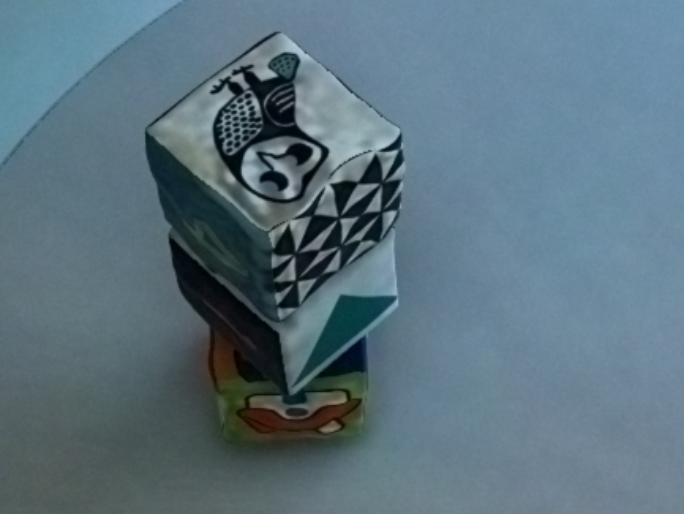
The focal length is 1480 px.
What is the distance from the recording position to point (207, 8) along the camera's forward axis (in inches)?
37.91

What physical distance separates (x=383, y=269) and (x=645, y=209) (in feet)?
0.804

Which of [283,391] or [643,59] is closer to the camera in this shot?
[283,391]

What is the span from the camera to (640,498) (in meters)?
0.795

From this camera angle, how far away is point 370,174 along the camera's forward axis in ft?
2.050

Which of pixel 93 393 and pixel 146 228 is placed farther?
pixel 146 228

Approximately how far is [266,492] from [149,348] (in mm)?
110

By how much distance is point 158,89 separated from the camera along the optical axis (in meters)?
0.931

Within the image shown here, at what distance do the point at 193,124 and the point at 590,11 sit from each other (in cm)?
41.6

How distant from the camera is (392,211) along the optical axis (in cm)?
66.9

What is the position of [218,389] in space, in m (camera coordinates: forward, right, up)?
(0.747, -0.062, -0.067)

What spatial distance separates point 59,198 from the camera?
2.926ft

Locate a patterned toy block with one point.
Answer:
(277, 193)

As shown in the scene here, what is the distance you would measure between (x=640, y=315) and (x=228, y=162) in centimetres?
33.2

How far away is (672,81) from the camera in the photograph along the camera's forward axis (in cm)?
93.6

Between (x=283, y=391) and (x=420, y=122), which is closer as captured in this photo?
(x=283, y=391)

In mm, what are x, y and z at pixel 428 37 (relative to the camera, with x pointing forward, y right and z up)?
(953, 56, 139)

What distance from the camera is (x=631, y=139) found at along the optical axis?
914 mm
